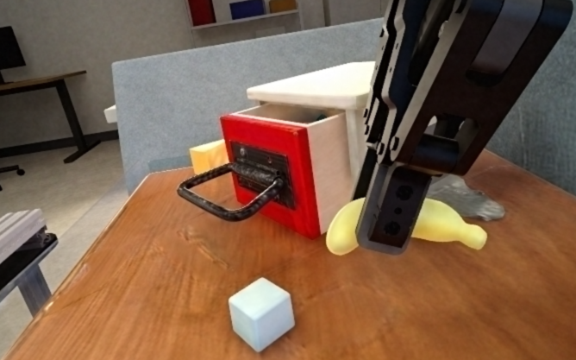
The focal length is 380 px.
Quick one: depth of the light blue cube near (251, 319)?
The camera is 18.6 centimeters from the light blue cube near (251, 319).
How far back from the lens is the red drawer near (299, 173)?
The camera is 26.8 centimeters from the red drawer near (299, 173).
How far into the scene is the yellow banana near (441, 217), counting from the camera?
Looks like 17.0 centimeters.
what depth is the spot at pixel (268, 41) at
The camera is 57.8 centimeters from the spot at pixel (268, 41).
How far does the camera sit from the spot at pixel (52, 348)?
Maybe 21.6 centimeters.
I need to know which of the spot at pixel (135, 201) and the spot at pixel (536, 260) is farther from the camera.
The spot at pixel (135, 201) is further away.
